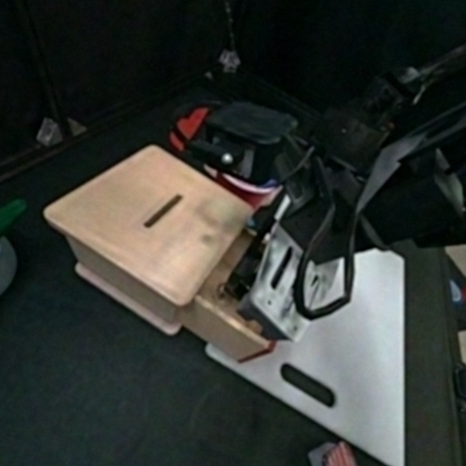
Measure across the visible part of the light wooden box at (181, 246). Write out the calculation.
Physical span ≈ 18.1 cm
Edge pixels: (137, 314), (221, 186)
Span in pixels = √((221 - 137)² + (314 - 186)²) = 153 px
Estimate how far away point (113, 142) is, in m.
0.42
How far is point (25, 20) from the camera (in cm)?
25.0
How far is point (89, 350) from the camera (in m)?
0.25
